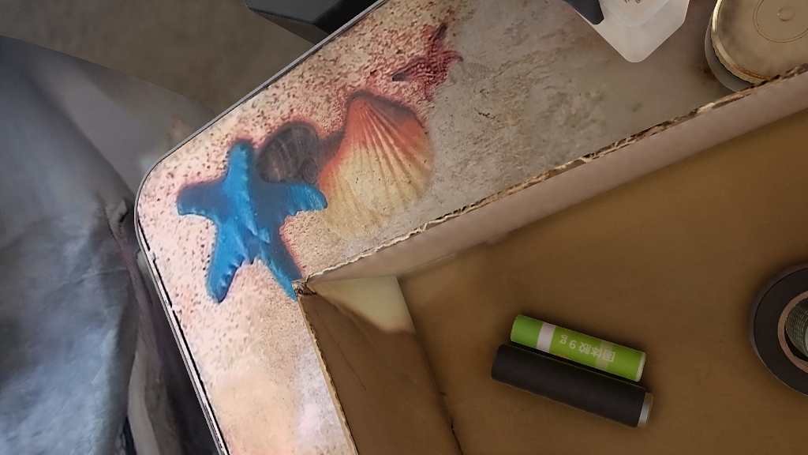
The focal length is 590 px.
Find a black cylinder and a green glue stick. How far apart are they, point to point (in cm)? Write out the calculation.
Black cylinder: pixel (576, 387), depth ~ 29.7 cm
Green glue stick: pixel (578, 350), depth ~ 30.1 cm
Offset across the image ~ 1.8 cm
Depth offset = 30.1 - 29.7 = 0.4 cm
Distance = sqrt(offset across the image**2 + depth offset**2) = sqrt(1.8**2 + 0.4**2) = 1.8 cm
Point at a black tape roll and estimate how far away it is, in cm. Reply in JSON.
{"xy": [787, 288], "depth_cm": 26.4}
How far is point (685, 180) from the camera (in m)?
0.30
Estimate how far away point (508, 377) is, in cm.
31.0
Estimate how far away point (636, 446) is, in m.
0.30
